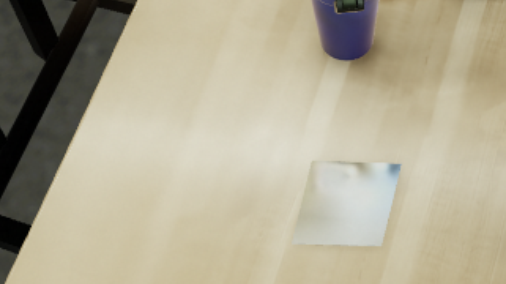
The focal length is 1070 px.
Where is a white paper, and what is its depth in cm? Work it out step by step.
Pixel: (353, 198)
Endpoints: (301, 202), (390, 205)
Apparent size = √((390 − 301)² + (205 − 202)²) = 89 px
Real size ≈ 9.7 cm
Depth = focal length × real size ÷ apparent size = 1070 × 9.7 ÷ 89 = 116.6 cm
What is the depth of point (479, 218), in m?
1.154
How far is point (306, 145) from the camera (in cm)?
123.8
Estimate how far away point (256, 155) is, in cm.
124.4
